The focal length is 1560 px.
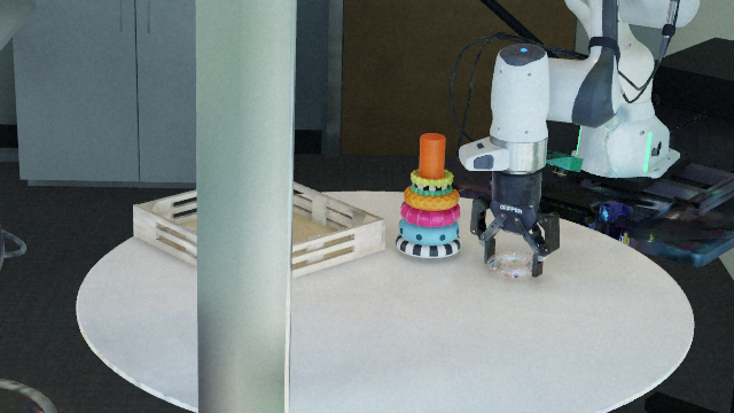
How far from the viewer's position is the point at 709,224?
9.245ft

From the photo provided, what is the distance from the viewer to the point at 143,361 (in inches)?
82.74

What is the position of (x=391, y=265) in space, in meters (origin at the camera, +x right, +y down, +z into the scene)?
(0.039, 0.093, 2.449)

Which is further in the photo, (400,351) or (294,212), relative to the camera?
(294,212)

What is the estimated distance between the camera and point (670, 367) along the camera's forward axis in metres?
2.13

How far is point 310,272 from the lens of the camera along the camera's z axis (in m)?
2.41

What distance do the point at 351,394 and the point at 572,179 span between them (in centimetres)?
108.3

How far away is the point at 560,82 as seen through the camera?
7.725 feet

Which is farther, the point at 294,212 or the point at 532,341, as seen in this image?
the point at 294,212

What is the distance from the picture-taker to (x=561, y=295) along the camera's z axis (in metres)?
2.35

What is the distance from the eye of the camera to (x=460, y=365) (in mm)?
2117

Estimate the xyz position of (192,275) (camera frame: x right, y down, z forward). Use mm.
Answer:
(-268, 106, 2388)

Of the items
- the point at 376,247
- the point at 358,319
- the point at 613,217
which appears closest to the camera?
the point at 358,319

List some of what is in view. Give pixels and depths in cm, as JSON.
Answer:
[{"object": "blue ring", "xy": [423, 236], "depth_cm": 245.5}, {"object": "orange ring", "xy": [424, 204], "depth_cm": 244.4}, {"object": "clear ring", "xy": [521, 272], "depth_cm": 238.7}, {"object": "wooden tray", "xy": [311, 247], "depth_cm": 240.9}, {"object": "chair", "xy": [24, 391], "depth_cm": 373.5}]

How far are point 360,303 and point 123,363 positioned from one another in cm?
38.7

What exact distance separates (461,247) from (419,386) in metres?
0.51

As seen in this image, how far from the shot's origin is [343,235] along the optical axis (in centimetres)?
243.7

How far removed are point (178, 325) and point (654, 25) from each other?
110.0 centimetres
